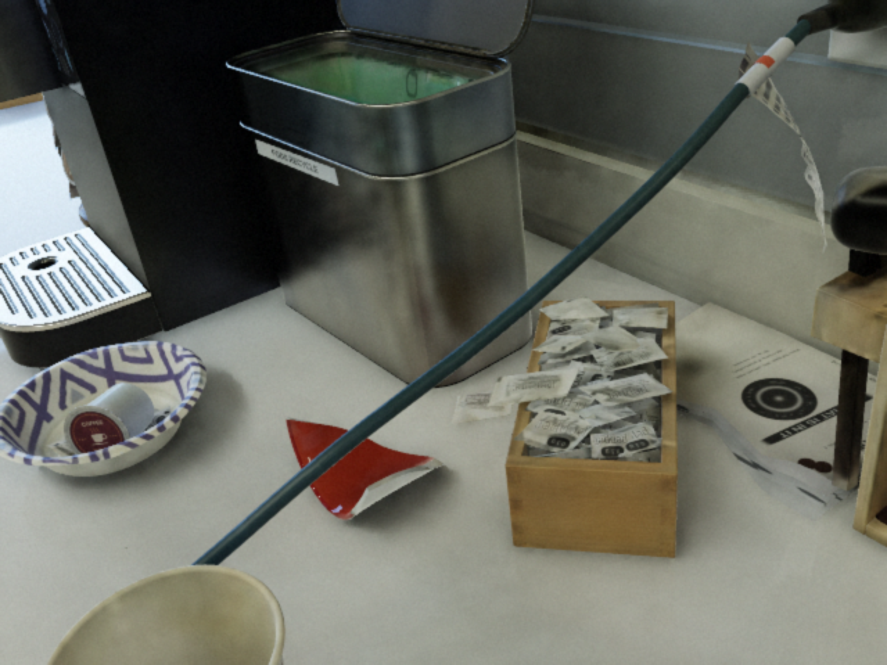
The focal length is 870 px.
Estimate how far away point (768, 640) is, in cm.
42.3
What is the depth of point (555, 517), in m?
0.48
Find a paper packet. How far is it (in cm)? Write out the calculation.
Pixel: (646, 352)
Edge pixels: (597, 361), (659, 346)
Apparent size = √((659 − 597)² + (361 − 346)²) = 64 px
Actual size ≈ 4.0 cm
Distance = focal length × actual size / apparent size = 870 × 4.0 / 64 = 54.4 cm
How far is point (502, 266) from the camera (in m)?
0.63
